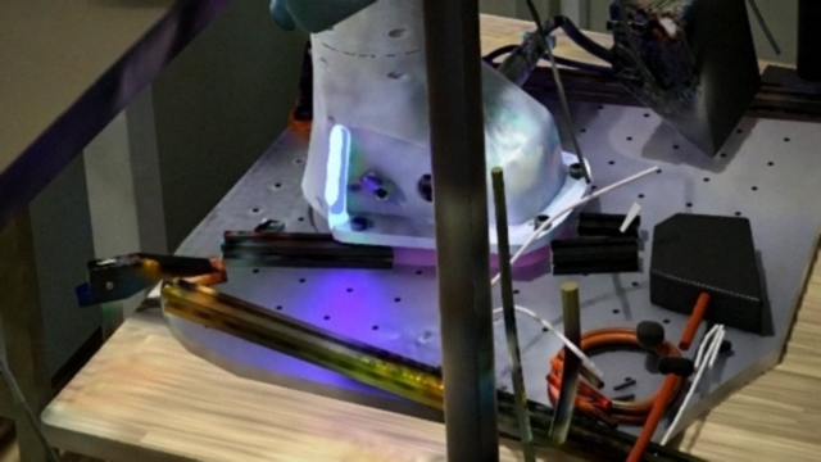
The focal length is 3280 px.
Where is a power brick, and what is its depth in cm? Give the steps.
Location: (707, 247)
Endpoints: (649, 268), (759, 276)
Apparent span = sqrt((759 - 649)^2 + (276 - 268)^2) = 110 px
Real span ≈ 8.1 cm
Depth = focal length * real span / apparent span = 3280 * 8.1 / 110 = 241.5 cm
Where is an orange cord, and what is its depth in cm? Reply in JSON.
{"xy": [626, 335], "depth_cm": 236.8}
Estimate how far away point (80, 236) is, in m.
3.722
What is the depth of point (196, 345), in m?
2.410
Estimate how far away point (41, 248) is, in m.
3.644
